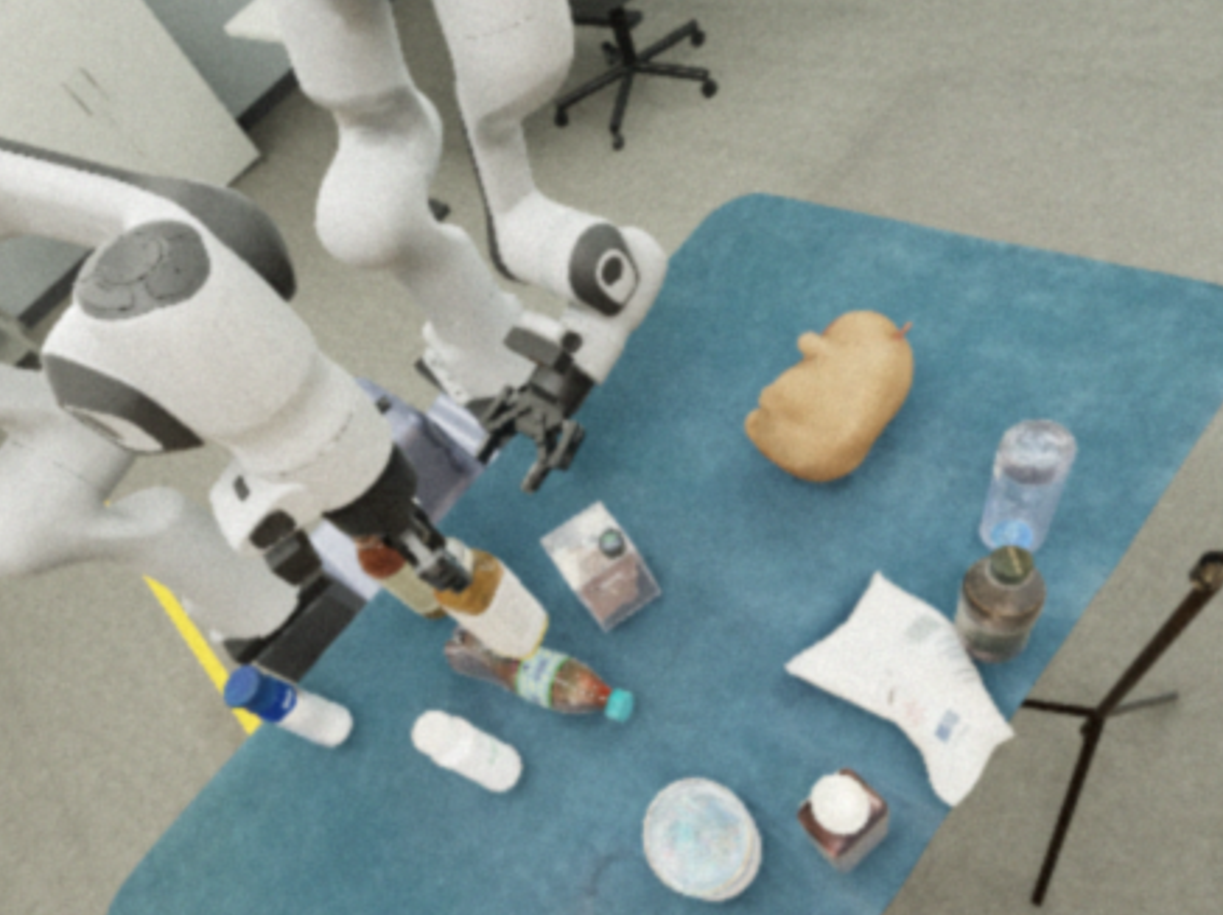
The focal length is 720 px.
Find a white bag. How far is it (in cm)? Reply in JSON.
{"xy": [947, 698], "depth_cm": 65.5}
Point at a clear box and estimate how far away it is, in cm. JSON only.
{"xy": [589, 572], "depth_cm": 77.5}
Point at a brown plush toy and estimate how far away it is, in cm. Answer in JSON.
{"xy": [818, 421], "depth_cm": 75.8}
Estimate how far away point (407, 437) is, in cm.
113.9
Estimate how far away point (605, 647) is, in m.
0.851
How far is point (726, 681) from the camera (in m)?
0.780
